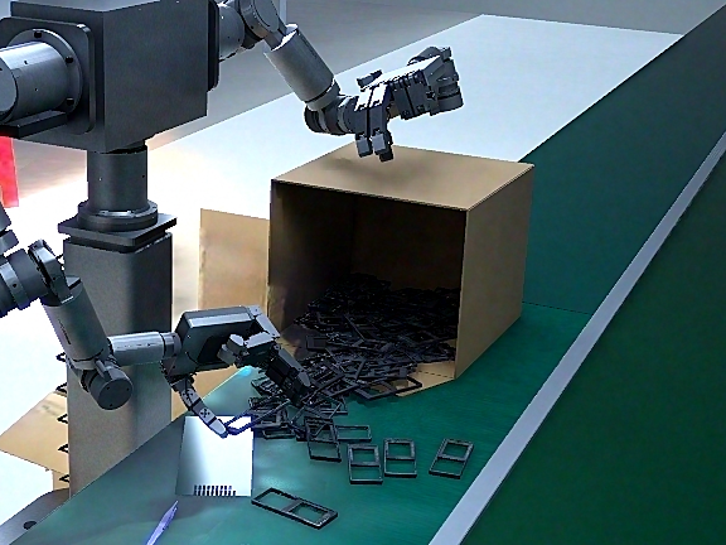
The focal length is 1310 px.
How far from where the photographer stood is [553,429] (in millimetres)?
2296

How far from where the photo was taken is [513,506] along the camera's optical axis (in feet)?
6.648

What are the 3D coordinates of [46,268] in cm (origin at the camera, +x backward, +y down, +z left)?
(-182.9, -0.6, 44.3)

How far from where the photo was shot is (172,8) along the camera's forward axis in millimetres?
2109

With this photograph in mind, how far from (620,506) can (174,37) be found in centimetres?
103.1

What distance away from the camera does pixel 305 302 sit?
8.960ft

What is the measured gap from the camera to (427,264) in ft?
9.364

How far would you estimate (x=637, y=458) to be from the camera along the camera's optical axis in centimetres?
220.6

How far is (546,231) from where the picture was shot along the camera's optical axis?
3.424m

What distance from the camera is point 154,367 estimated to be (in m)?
2.275

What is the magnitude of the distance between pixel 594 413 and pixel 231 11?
986mm

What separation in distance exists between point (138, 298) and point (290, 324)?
552mm

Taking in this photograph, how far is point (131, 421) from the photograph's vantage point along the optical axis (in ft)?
7.366

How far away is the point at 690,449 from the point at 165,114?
105.0 cm

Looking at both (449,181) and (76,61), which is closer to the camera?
(76,61)

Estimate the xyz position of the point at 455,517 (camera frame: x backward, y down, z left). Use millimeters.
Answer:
(-1961, 366, -138)

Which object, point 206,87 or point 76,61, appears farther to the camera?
point 206,87

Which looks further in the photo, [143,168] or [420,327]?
[420,327]

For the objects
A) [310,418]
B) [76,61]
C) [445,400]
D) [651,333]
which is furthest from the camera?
[651,333]

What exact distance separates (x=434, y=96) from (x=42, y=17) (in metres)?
0.769

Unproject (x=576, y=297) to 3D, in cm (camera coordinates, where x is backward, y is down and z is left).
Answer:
(-295.0, 5.5, -47.9)

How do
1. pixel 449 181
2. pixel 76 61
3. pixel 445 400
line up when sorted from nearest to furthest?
pixel 76 61 < pixel 445 400 < pixel 449 181

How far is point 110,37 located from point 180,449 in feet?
2.202
